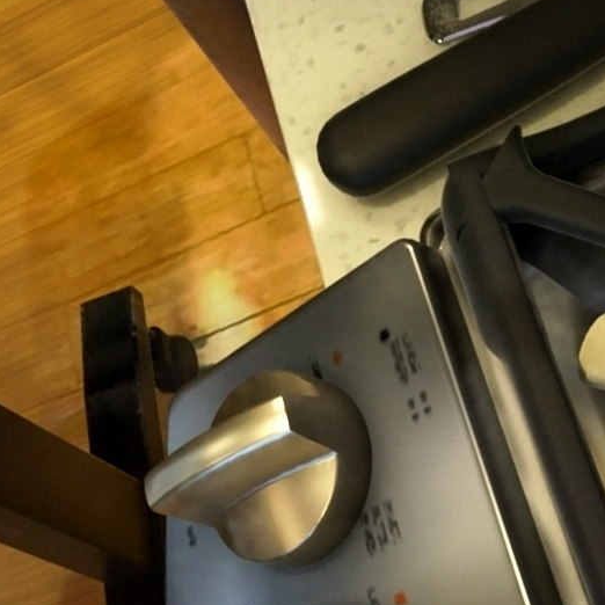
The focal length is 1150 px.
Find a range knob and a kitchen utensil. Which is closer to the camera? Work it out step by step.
Range knob: pixel (306, 481), depth ~ 29.8 cm
Kitchen utensil: pixel (490, 67), depth ~ 33.7 cm
Comparison: 29.8 < 33.7
Closer: range knob
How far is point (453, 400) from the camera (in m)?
0.290
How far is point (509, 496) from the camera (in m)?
0.278
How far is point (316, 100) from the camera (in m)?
0.384
